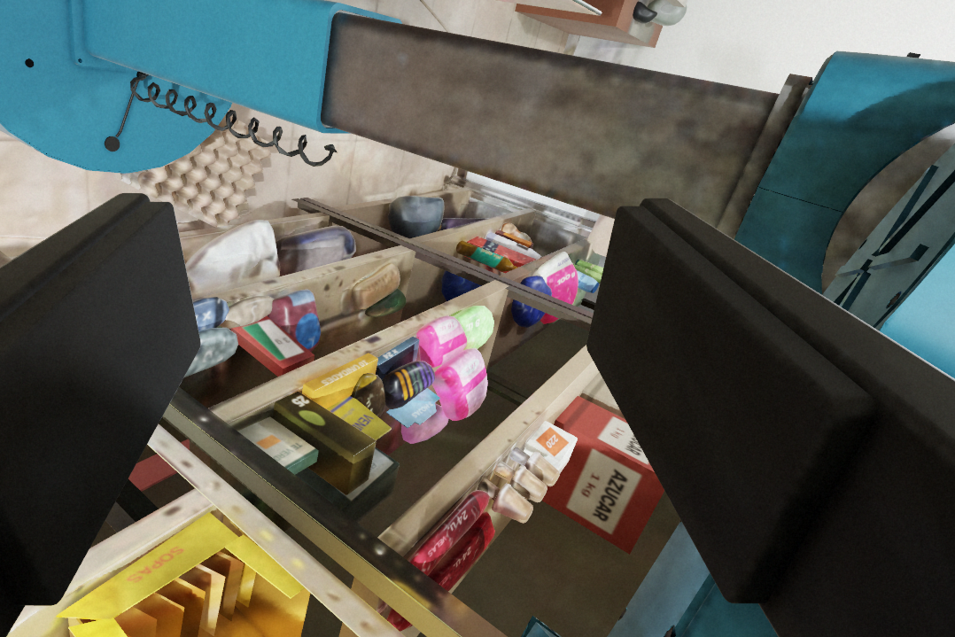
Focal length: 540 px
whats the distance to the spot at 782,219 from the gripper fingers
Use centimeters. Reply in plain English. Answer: Measured from the fingertips, the spot at 782,219 is 40.6 centimeters away.
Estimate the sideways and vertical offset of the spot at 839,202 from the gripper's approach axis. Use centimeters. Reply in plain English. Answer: The in-plane displacement from the gripper axis to the spot at 839,202 amounts to 28.6 centimeters right and 7.9 centimeters down.
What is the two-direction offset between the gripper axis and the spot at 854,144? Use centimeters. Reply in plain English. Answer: In the gripper's own frame, pointing the fingers straight at the spot at 854,144 calls for a shift of 28.8 centimeters right and 4.5 centimeters down.
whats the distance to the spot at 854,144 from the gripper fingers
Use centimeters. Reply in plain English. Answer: Measured from the fingertips, the spot at 854,144 is 40.4 centimeters away.
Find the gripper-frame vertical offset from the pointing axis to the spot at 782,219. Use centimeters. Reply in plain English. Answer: The TCP, moving up or down in the gripper's frame to center on the spot at 782,219, needs to go 9.8 centimeters down.
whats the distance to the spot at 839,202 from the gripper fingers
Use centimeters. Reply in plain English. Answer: Measured from the fingertips, the spot at 839,202 is 40.1 centimeters away.
